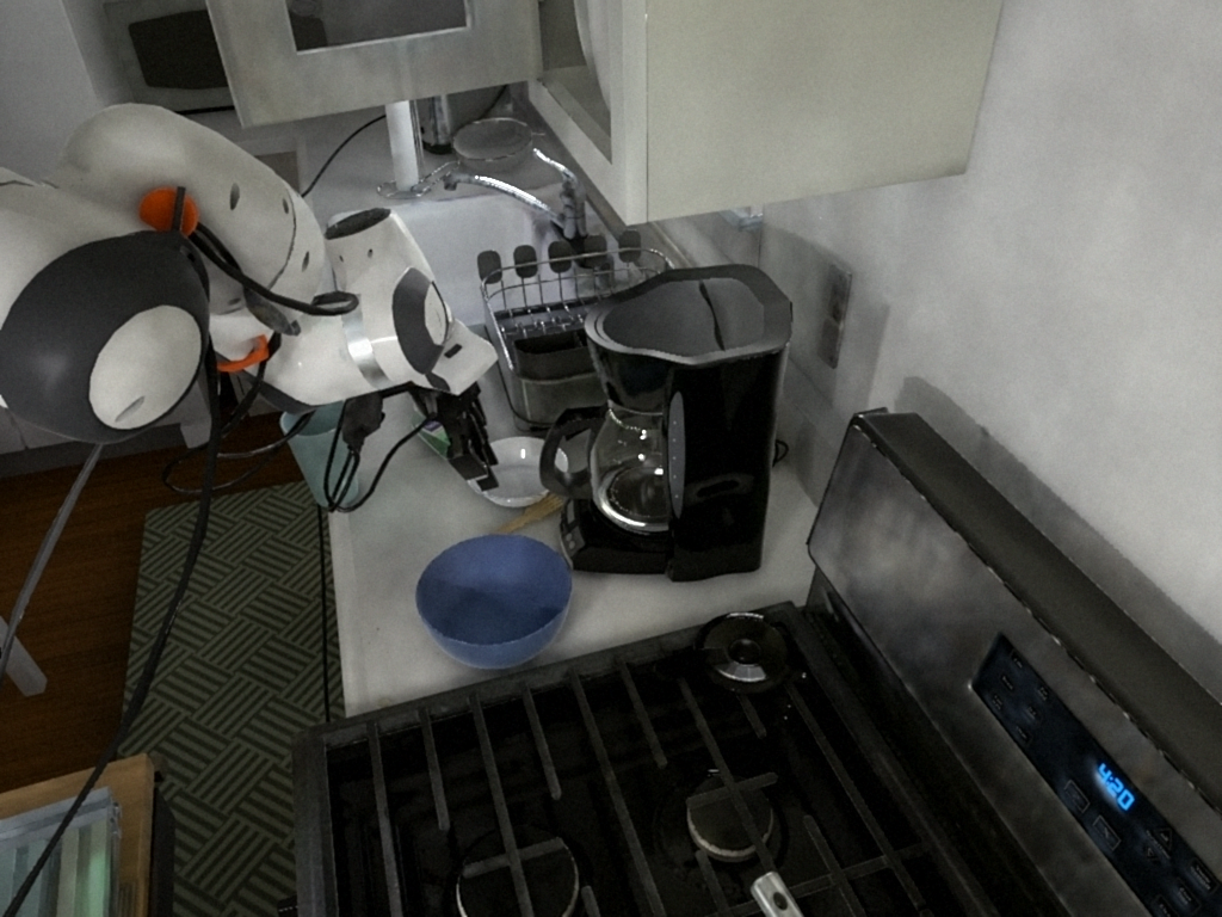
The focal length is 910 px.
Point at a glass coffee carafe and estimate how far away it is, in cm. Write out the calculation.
Location: (634, 460)
Endpoints: (603, 403), (603, 514)
Size in pixels = 514 - 403 = 111 px
Physical size: about 13.5 cm
Depth = focal length * physical size / size in pixels = 910 * 13.5 / 111 = 110.7 cm
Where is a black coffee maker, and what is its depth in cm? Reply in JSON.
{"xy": [718, 330], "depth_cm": 94.0}
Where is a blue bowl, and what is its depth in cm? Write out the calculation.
Location: (523, 592)
Endpoints: (415, 601), (570, 601)
Size in pixels = 570 - 415 = 155 px
Physical size: about 17.0 cm
Depth = focal length * physical size / size in pixels = 910 * 17.0 / 155 = 99.8 cm
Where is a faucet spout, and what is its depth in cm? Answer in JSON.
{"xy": [556, 217], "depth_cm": 178.8}
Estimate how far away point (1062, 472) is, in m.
0.793
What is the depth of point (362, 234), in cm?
84.4
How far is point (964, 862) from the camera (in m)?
0.774
